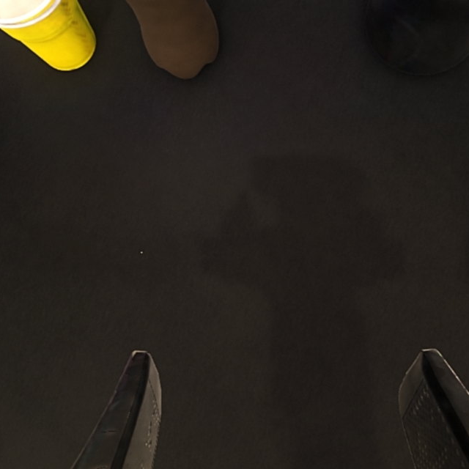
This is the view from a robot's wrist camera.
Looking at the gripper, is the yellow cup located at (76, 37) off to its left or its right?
I'd say left.
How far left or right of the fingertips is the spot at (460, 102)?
16.7 cm to the right, roughly.
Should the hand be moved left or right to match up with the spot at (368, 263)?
right
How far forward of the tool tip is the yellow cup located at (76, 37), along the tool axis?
Estimated 30.5 cm.
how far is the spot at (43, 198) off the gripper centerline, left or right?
For the spot at (43, 198): 18.1 cm to the left.
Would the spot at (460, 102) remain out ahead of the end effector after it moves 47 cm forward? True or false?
false
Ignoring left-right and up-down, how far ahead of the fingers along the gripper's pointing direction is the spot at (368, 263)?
About 18.1 cm along the axis.
